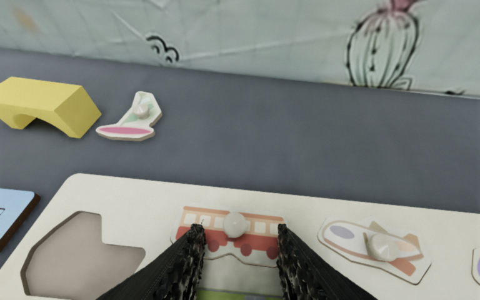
[request] How far ahead of your fingertips is the yellow arch block at column 67, row 99, counting only the way the gripper faces? Tell me briefly.
[reply] I'd say 63 mm.
[request] How far does the hand need to go straight ahead to be even with the surface at column 14, row 4? Tell me briefly.
[reply] 150 mm ahead.
[request] Do you know how far the fingertips are from the surface at column 275, row 39? Tell me briefly.
[reply] Around 172 mm, I'd say.
[request] how far do my fingers have to go to hit the surface at column 142, row 150, each way
Reply in plain English.
[reply] 72 mm left, 21 mm up and 60 mm forward, relative to the hand.
[request] Determine the lateral and vertical displacement of the end effector required to align it with the yellow arch block at column 67, row 99 in the gripper's frame. Tell me briefly.
[reply] Shift it 119 mm left and 57 mm up.
[request] how much to move the arm left or right and up or down so it lines up with the surface at column 14, row 4
Tell me briefly.
[reply] I'd say 220 mm left and 139 mm up.
